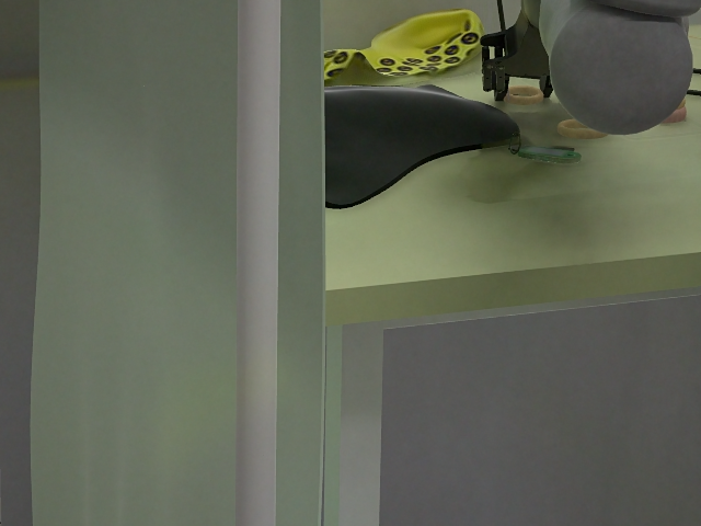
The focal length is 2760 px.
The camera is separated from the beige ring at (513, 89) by 2.27 m.
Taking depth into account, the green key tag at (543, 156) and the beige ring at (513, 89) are 0.19 m apart.
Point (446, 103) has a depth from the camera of 2.17 m.
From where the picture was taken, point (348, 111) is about 2.12 m away.
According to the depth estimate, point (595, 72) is 1.67 m from the camera.
